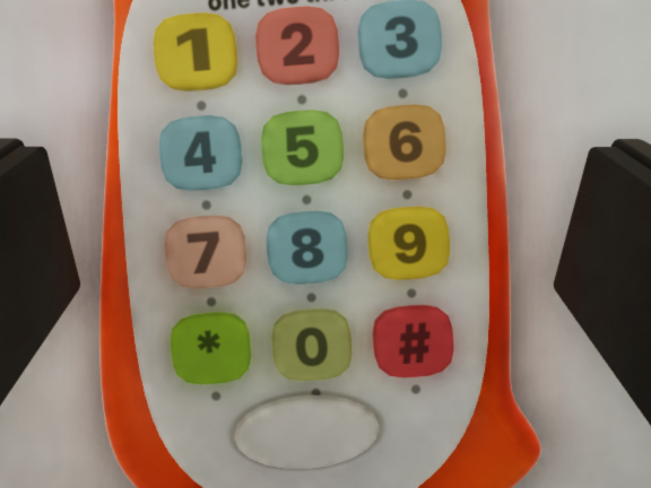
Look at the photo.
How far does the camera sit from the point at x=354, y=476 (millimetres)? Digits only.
82

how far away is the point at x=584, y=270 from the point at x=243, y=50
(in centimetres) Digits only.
5.7

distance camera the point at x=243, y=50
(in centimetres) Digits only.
7.7

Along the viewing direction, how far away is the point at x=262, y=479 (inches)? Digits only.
3.2

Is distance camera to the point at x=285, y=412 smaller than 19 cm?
Yes

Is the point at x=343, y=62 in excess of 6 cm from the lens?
Yes

